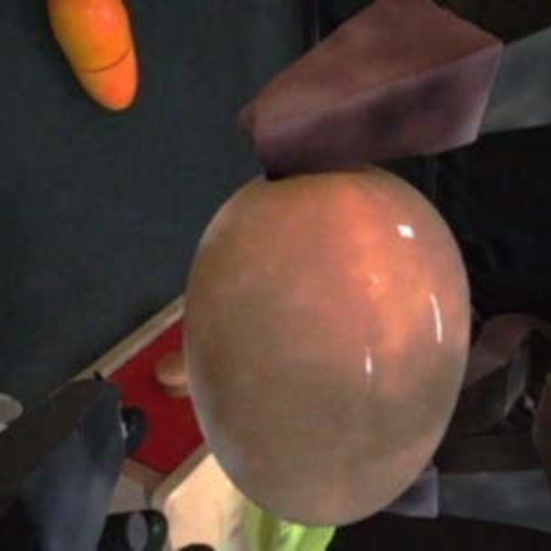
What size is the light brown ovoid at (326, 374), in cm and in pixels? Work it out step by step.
Physical size: about 5.1 cm
Edge pixels: (326, 174), (326, 526)
Size in pixels = 526 - 174 = 352 px
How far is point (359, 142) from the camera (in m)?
0.10
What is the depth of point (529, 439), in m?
0.16
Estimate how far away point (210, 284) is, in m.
0.10
